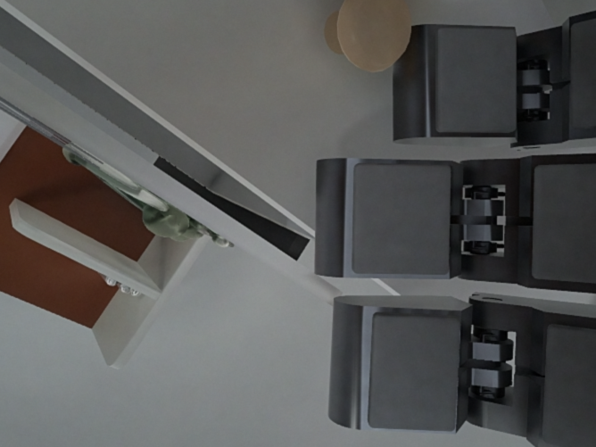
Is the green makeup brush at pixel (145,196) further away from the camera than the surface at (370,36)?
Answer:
Yes.
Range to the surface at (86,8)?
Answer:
Approximately 9.8 cm.
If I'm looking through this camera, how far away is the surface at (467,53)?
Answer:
Looks like 12.2 cm.
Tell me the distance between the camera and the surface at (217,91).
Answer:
Roughly 11.6 cm from the viewpoint.
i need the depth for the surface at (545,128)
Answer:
I'd estimate 13.2 cm.
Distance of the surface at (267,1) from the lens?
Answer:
It's 11.7 cm away.
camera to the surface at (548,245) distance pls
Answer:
That's 11.0 cm.
